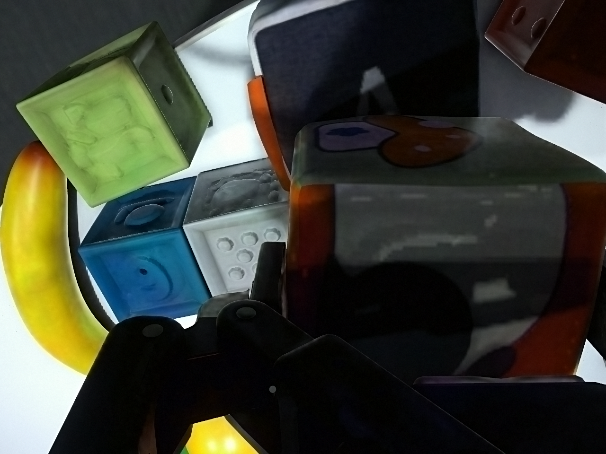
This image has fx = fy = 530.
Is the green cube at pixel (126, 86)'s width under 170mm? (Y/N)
Y.
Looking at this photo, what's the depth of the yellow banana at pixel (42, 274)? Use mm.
293mm.
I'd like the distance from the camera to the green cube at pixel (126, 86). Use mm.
217mm.
